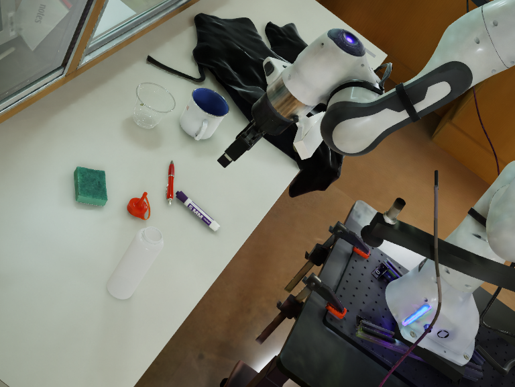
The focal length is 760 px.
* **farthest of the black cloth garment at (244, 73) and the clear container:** black cloth garment
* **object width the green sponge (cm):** 6
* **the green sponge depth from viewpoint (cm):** 155
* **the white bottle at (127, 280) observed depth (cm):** 138
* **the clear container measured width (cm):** 10
